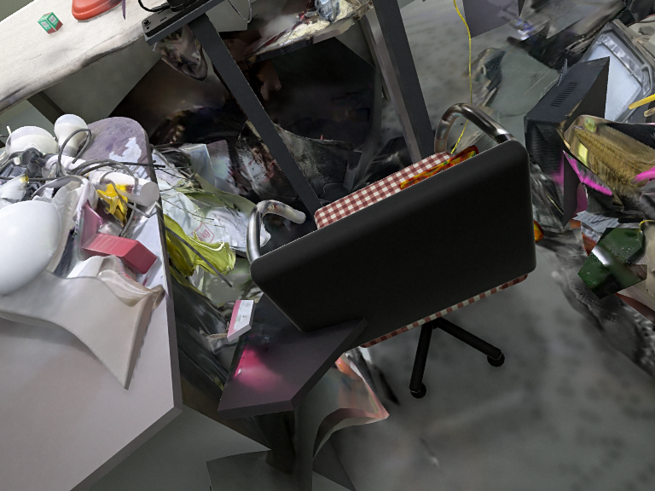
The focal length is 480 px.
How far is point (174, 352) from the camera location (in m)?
0.576

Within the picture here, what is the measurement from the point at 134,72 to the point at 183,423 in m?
1.369

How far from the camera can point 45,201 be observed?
720mm

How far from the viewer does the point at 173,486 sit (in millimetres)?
962

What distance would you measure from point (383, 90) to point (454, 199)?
5.163 feet

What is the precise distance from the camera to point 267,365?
68.8 cm

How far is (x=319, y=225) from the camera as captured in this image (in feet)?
3.638

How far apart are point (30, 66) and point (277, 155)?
2.027 ft

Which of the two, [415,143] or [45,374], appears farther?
[415,143]

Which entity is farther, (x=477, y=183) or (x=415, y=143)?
(x=415, y=143)

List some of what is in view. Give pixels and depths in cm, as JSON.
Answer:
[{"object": "dark grey angular panel", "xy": [264, 363], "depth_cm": 69.2}, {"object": "red box", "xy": [135, 252], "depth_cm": 63.9}, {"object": "chair", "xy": [314, 282], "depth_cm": 64.7}, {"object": "white rounded shell", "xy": [25, 245], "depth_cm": 63.7}]

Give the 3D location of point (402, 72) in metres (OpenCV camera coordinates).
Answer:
(0.189, -0.433, 1.208)

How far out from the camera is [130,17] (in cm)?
107.8

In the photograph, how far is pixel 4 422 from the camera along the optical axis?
0.601m

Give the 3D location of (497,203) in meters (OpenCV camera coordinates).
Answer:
(0.219, -0.054, 0.619)

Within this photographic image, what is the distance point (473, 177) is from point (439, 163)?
511mm

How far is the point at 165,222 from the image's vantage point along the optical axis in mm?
1240

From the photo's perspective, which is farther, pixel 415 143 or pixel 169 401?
pixel 415 143
